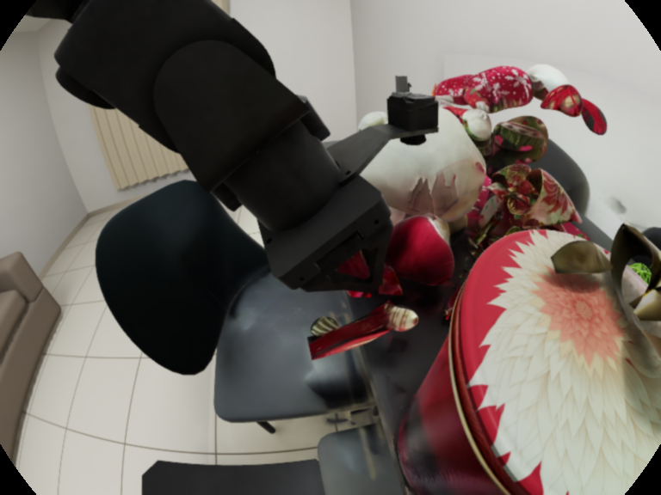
What's the range from the camera to the plush toy at <468, 88>? Round it. 26 cm
closer one? the spot at pixel <404, 55> / the gold striped ribbon bow at <573, 259> the gold striped ribbon bow at <573, 259>
Estimate the distance from the camera to the spot at pixel <203, 317>. Round it. 54 cm
